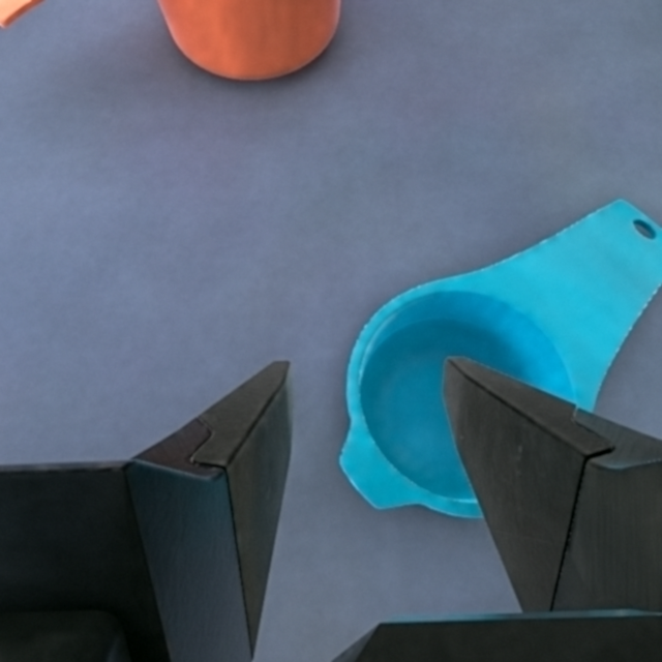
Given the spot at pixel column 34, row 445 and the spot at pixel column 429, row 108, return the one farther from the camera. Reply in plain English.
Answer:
Comparing the spot at pixel column 429, row 108 and the spot at pixel column 34, row 445, the more distant object is the spot at pixel column 429, row 108.
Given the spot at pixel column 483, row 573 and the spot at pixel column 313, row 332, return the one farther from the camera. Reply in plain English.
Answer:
Comparing the spot at pixel column 313, row 332 and the spot at pixel column 483, row 573, the more distant object is the spot at pixel column 313, row 332.
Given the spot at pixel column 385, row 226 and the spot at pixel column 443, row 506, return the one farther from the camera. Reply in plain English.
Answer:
Comparing the spot at pixel column 443, row 506 and the spot at pixel column 385, row 226, the more distant object is the spot at pixel column 385, row 226.
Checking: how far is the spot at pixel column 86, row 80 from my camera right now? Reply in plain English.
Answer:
The spot at pixel column 86, row 80 appears at a camera distance of 22 cm.
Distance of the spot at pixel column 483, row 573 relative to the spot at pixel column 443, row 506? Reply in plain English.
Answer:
The segment joining the spot at pixel column 443, row 506 and the spot at pixel column 483, row 573 has a length of 4 cm.
